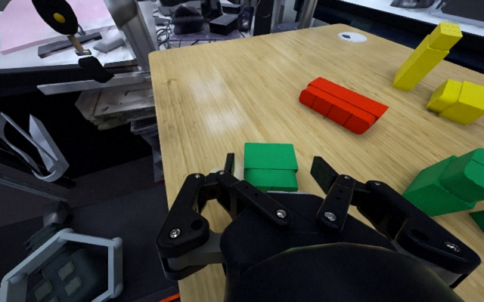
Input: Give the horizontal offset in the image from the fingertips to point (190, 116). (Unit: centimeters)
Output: It's 13.4 centimeters to the left.
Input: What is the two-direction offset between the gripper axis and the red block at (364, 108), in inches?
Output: The gripper should go 6.2 inches to the right and 1.9 inches up.
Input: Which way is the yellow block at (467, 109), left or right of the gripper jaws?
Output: Right for the yellow block at (467, 109).
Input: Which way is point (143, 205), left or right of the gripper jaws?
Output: Left, judging by the image.
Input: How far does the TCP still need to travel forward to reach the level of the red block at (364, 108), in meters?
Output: 0.089 meters or so.
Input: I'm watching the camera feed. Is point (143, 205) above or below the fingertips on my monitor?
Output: In the image, point (143, 205) is below the fingertips.
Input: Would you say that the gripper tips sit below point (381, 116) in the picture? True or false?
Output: True.
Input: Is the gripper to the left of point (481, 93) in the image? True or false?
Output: true
